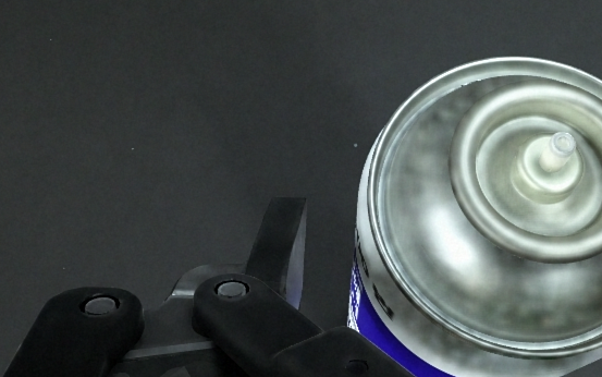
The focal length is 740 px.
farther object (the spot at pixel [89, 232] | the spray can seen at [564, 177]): the spot at pixel [89, 232]
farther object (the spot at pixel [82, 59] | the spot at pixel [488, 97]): the spot at pixel [82, 59]
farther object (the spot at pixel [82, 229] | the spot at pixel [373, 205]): the spot at pixel [82, 229]
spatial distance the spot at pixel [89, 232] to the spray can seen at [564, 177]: 23.3 cm
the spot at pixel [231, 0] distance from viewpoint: 34.7 cm
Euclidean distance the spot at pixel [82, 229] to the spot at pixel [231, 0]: 12.4 cm
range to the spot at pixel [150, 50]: 33.9 cm
